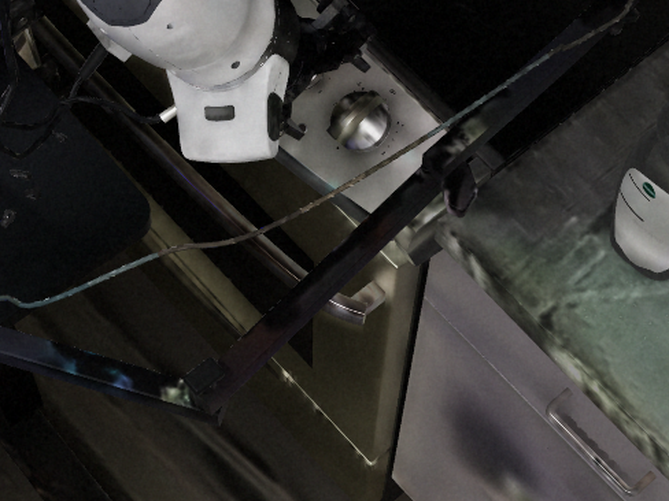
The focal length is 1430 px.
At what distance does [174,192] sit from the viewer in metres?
1.685

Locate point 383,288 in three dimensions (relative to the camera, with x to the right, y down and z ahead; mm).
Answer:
(45, 35, 1320)

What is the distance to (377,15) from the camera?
1.255m

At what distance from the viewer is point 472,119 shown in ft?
3.435

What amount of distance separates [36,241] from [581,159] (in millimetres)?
451

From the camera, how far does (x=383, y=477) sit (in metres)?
1.844

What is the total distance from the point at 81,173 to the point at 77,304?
38.95 inches

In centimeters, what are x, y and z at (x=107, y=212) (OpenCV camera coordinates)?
(-17.9, -3.0, 115.9)

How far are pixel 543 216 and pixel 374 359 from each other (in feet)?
1.161

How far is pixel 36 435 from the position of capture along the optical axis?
195.7 cm

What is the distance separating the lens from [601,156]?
120.2cm

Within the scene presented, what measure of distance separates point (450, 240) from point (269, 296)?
49.6cm

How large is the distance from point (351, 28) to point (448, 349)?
427 millimetres

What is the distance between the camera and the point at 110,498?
6.581 feet

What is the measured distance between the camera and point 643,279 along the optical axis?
1.150 m

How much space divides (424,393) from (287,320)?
55.9 cm

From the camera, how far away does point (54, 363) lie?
3.301ft

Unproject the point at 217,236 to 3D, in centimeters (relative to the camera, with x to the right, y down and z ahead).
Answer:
(-13.3, -1.6, 165.6)
